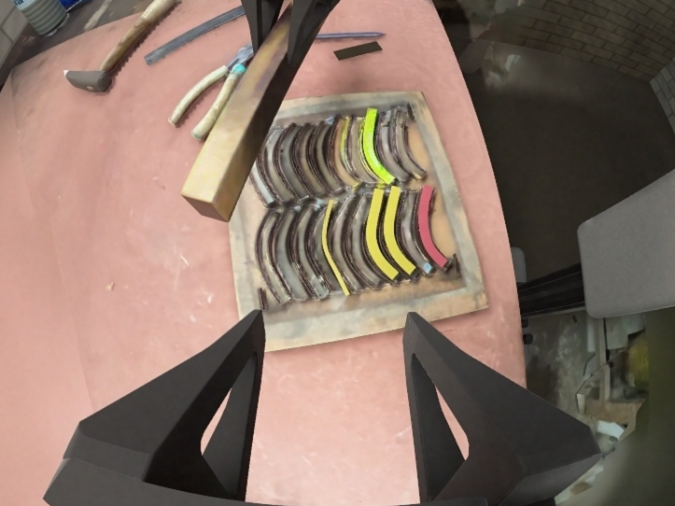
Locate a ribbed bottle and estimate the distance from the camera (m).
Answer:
(46, 4), 0.404 m

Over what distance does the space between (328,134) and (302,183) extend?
6.1 cm

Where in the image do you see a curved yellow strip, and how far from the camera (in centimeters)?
(380, 258), 29.5 centimeters

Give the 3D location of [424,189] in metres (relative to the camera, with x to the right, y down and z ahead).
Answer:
(0.082, -0.060, 0.312)

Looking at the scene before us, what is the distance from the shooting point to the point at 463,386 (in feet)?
0.21

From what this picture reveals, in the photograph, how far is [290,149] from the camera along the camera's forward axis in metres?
0.33

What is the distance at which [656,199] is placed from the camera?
30.4 centimetres

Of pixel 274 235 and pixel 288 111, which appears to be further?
pixel 288 111

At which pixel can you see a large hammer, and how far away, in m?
(80, 81), 0.353 m

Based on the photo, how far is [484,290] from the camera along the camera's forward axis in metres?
0.29

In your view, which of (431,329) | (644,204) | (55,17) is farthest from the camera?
(55,17)

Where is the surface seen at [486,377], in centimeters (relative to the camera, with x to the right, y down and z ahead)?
(3.3, 2.8, 6.7)

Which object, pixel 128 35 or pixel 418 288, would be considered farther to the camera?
pixel 128 35

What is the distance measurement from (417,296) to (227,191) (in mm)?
183

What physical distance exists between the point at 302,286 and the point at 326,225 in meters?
0.06

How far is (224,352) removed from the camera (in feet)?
0.26

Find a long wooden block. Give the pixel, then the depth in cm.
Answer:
[268, 72], 22.4 cm

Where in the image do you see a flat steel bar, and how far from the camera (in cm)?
(216, 21), 39.7 cm

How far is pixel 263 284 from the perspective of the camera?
296mm

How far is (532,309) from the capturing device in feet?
2.66

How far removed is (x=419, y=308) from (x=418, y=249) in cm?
5.4

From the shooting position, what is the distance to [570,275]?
667 mm
